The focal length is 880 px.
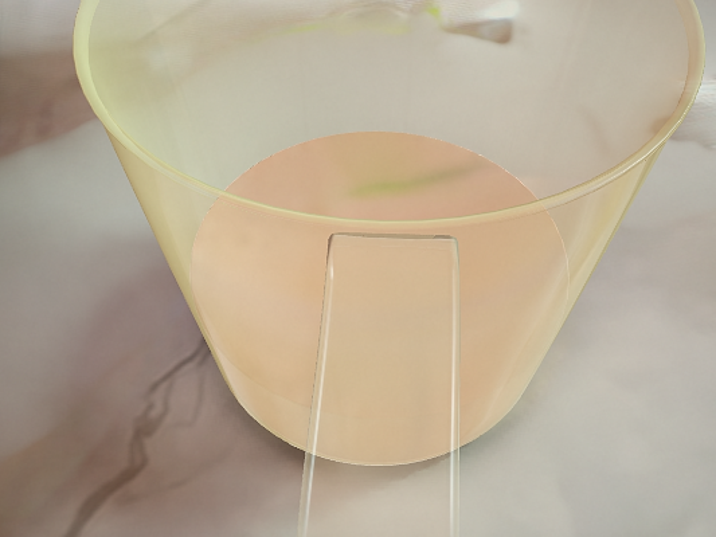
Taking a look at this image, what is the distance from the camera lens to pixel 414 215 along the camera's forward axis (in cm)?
28.0

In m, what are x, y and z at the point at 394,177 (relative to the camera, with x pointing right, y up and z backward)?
(0.012, 0.030, -0.291)

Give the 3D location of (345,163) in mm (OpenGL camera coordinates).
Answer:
(-4, 36, -295)

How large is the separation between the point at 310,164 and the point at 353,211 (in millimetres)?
26

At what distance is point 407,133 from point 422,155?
0.48 inches

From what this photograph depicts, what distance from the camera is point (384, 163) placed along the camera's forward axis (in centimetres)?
29.5

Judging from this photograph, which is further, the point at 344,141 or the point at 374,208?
the point at 344,141

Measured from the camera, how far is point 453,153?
29.9cm

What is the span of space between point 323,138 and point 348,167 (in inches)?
0.66

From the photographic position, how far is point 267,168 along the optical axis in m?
0.293

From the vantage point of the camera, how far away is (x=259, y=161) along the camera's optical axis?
0.296 metres

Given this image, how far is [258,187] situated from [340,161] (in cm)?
2.9

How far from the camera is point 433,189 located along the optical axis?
287mm

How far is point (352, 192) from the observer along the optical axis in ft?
0.939

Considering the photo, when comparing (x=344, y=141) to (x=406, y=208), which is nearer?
(x=406, y=208)

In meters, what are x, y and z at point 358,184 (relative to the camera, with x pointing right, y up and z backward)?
(0.000, 0.028, -0.289)

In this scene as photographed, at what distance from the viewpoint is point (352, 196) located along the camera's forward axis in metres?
0.285

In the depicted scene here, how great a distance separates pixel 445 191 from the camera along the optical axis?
0.287 meters
